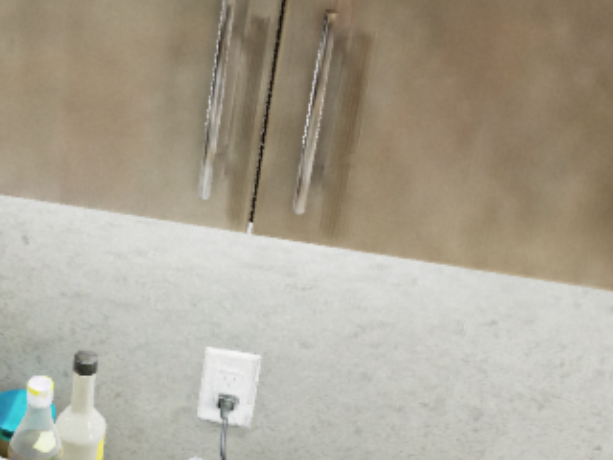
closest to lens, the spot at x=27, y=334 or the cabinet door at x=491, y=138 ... The cabinet door at x=491, y=138
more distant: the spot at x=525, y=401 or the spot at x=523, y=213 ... The spot at x=525, y=401
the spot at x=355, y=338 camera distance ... 1.85m
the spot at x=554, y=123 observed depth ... 1.39m
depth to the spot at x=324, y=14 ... 1.32m
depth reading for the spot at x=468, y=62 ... 1.37m
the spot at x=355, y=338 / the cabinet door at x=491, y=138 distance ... 0.51m
